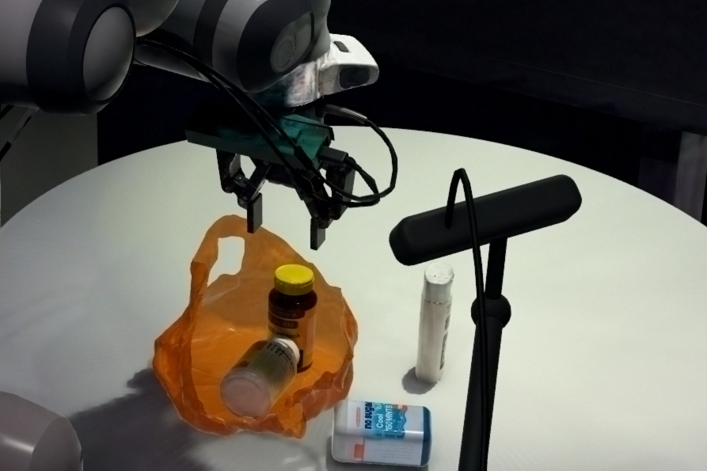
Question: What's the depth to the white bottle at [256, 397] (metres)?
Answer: 2.21 metres from the camera.

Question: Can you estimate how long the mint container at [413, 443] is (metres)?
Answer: That's around 0.10 metres.

